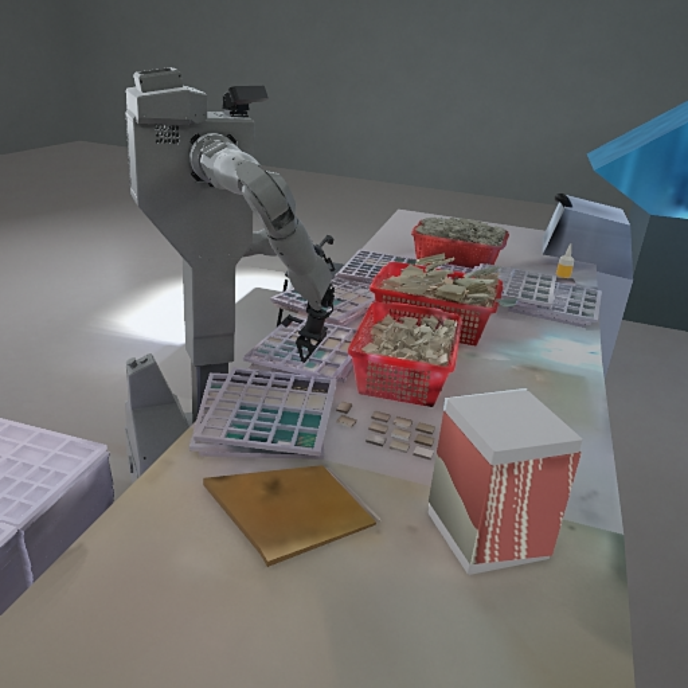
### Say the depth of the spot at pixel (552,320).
9.5 feet

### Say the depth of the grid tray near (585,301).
9.9 feet

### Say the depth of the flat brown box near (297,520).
5.1 feet

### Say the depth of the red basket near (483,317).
8.2 feet

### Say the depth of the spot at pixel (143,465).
7.7 feet

